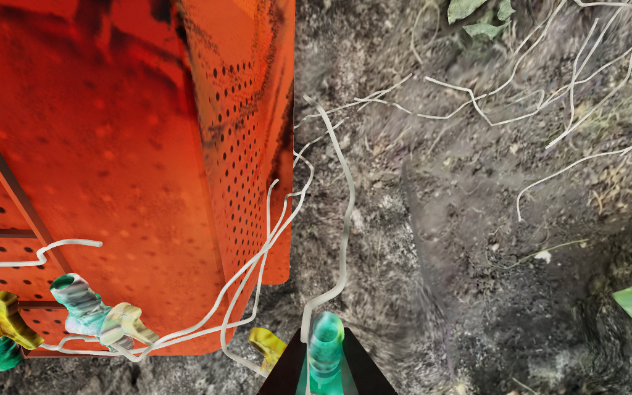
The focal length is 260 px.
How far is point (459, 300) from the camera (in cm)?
44.4
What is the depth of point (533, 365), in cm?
44.9
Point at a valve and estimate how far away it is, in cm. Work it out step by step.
Location: (103, 322)
Edges: (50, 290), (149, 344)
Span in pixels = √((149 - 50)² + (344 - 290)²) = 113 px
Actual span ≈ 8.2 cm
Depth = focal length × actual span / span in pixels = 260 × 8.2 / 113 = 18.9 cm
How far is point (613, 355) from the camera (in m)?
0.451
